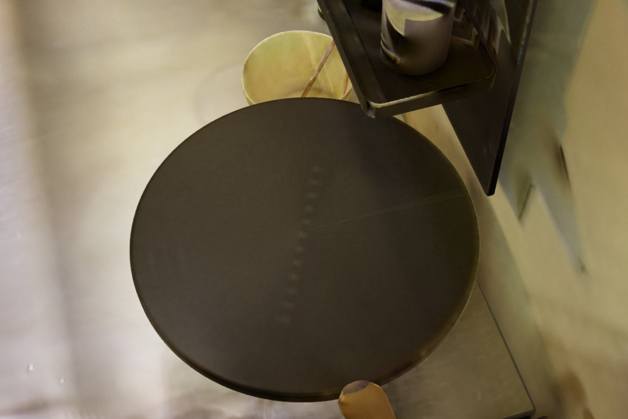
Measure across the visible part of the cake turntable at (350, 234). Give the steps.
Physical size ≈ 29.6 cm
Edge pixels: (138, 298), (471, 199)
Size in the image = sqrt((471 - 138)^2 + (298 - 199)^2) = 347 px
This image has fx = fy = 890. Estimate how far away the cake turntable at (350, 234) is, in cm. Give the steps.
Distance from the camera = focal length * physical size / size in the image = 890 * 29.6 / 347 = 75.9 cm
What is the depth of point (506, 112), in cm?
63.0
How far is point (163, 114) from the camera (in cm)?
101.2
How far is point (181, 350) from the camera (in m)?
0.708
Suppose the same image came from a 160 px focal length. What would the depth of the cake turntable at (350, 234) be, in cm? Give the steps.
Distance from the camera = focal length * physical size / size in the image = 160 * 29.6 / 347 = 13.6 cm
